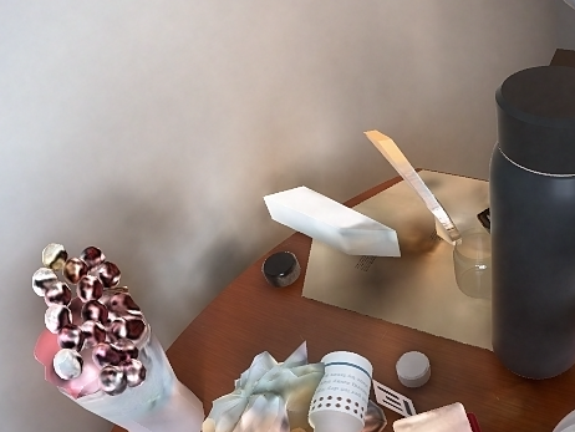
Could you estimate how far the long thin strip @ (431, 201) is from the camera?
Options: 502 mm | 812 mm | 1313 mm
502 mm
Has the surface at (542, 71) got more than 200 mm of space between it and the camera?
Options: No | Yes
Yes
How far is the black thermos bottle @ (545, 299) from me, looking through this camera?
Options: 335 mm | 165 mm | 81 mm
335 mm
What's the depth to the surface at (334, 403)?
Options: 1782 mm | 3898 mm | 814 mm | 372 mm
372 mm
